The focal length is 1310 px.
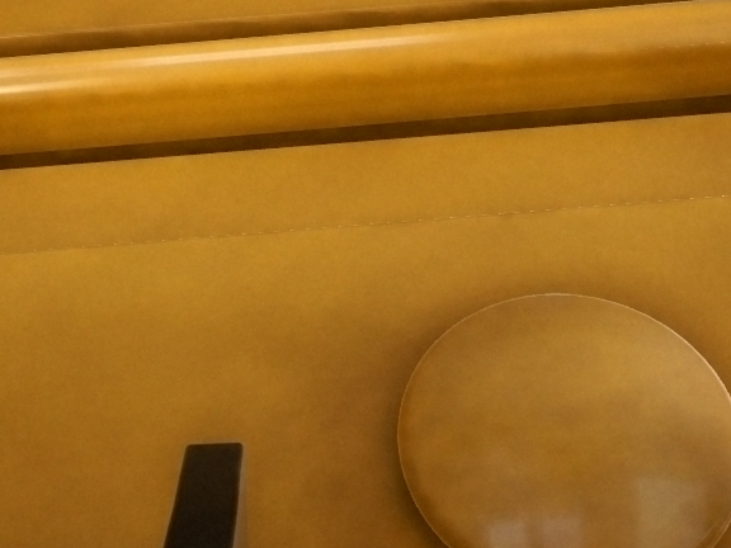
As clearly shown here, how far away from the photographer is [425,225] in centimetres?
22.0

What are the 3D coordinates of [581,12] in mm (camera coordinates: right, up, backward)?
(40, 48, -243)

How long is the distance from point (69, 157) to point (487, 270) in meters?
0.09

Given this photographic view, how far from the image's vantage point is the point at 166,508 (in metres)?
0.19

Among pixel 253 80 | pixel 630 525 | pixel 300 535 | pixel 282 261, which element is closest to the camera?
pixel 630 525

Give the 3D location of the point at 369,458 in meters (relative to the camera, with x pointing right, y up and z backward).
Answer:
(0.001, -0.027, -0.194)

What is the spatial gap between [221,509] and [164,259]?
8.4 cm

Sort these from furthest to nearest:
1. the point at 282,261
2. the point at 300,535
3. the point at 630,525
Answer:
the point at 282,261 > the point at 300,535 > the point at 630,525

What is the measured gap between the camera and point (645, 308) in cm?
21.0

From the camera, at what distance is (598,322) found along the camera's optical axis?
7.26 inches

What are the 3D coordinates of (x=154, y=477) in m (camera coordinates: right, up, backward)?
(-0.031, -0.030, -0.193)

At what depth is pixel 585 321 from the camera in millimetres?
184

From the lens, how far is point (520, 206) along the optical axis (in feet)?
0.74

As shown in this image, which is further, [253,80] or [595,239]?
[253,80]

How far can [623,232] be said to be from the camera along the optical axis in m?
0.22

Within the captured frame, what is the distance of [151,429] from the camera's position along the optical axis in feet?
0.65

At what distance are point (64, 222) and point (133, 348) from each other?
0.03 metres

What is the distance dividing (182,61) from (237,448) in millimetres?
105

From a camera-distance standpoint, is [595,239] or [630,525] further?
[595,239]

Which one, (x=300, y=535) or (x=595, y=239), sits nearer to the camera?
(x=300, y=535)

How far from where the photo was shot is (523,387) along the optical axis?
17.6cm

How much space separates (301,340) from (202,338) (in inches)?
0.62

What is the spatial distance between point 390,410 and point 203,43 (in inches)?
3.23
